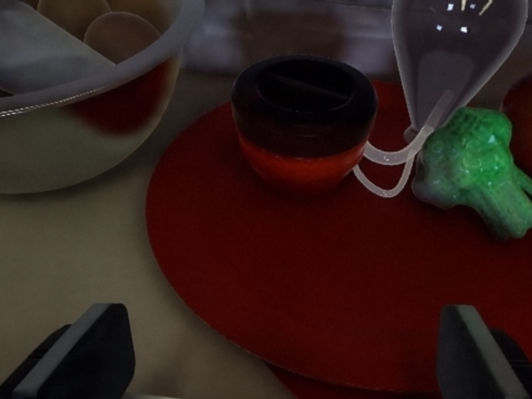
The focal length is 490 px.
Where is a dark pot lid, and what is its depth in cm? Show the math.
Pixel: (330, 101)
Edge pixels: (232, 106), (377, 106)
Size in pixels = 377 - 232 = 145 px
True size: about 6.4 cm
Depth = focal length * true size / size in pixels = 490 * 6.4 / 145 = 21.6 cm
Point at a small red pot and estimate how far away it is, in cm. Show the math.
Pixel: (315, 176)
Edge pixels: (247, 160), (354, 166)
Size in pixels = sqrt((354 - 247)^2 + (166 - 160)^2) = 107 px
True size: about 5.1 cm
Depth = focal length * true size / size in pixels = 490 * 5.1 / 107 = 23.4 cm
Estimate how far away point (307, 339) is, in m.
0.180
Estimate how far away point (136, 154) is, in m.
0.267
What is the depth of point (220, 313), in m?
0.184
